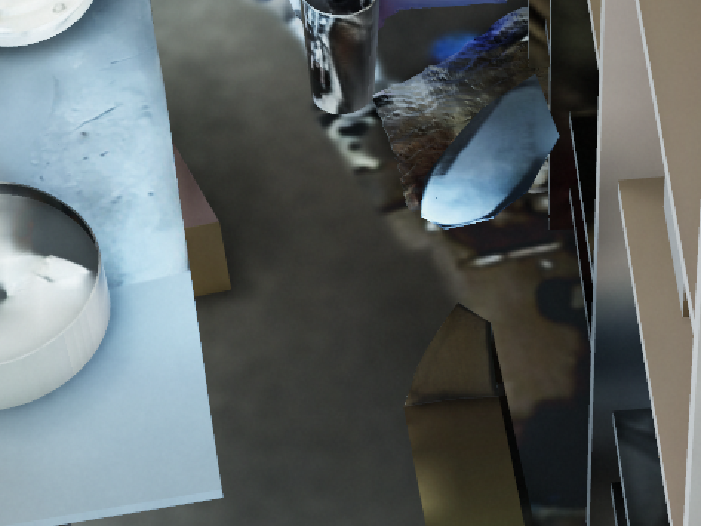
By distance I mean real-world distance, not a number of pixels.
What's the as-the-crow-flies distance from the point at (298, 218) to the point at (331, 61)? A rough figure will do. about 24 centimeters
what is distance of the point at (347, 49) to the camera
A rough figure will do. about 332 centimeters
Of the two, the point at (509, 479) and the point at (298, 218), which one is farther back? the point at (298, 218)
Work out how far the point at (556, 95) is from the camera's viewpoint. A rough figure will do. about 320 centimeters
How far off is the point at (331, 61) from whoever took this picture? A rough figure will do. about 334 centimeters
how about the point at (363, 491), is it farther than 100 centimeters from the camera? yep
